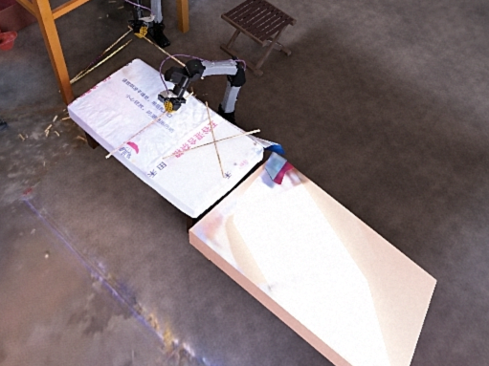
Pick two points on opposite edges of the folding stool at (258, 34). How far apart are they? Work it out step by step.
True size ~ 46.6 cm
Endpoints: (227, 11), (287, 56)
Apparent size = sqrt((287 - 227)**2 + (56 - 11)**2) = 75 px
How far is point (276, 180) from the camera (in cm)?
236.4
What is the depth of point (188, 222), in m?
2.38
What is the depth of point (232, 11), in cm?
302.8
